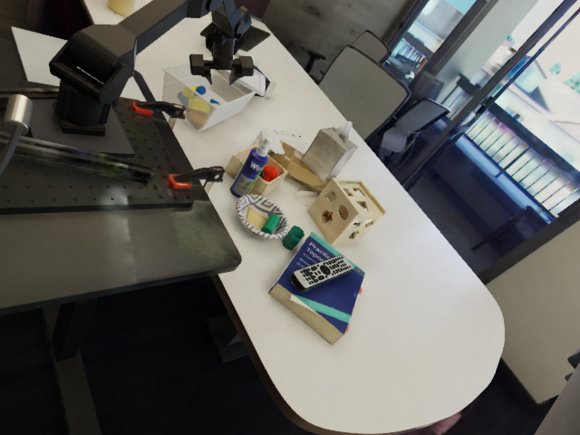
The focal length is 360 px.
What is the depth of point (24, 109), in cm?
45.6
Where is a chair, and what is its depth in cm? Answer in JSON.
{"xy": [419, 116], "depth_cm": 266.7}
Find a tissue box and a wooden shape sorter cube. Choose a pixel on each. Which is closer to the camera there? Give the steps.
Tissue box: pixel (333, 153), depth ~ 113.7 cm
Wooden shape sorter cube: pixel (336, 189), depth ~ 102.8 cm
Compare the depths: 102.8 < 113.7
Answer: wooden shape sorter cube
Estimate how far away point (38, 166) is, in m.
0.524
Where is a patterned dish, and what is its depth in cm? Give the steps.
Position in the image: (283, 226)
Edges: (237, 201), (286, 233)
Apparent size = sqrt((286 - 237)**2 + (233 - 201)**2) = 59 px
True size ~ 14.9 cm
Distance from the camera = focal length * true size / apparent size = 360 * 14.9 / 59 = 90.9 cm
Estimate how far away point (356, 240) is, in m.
1.124
